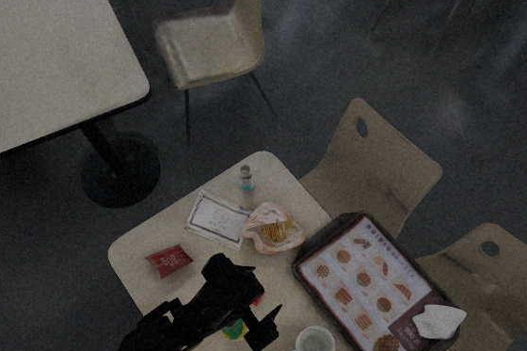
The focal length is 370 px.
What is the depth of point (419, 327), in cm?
96.6
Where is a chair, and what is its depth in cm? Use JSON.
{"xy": [215, 38], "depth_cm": 175.6}
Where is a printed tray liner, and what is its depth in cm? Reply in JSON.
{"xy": [369, 260], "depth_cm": 104.2}
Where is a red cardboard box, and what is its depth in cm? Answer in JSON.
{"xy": [172, 255], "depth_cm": 101.2}
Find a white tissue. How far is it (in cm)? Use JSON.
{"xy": [432, 320], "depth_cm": 95.6}
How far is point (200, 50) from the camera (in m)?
1.722
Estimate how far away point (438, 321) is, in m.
0.949
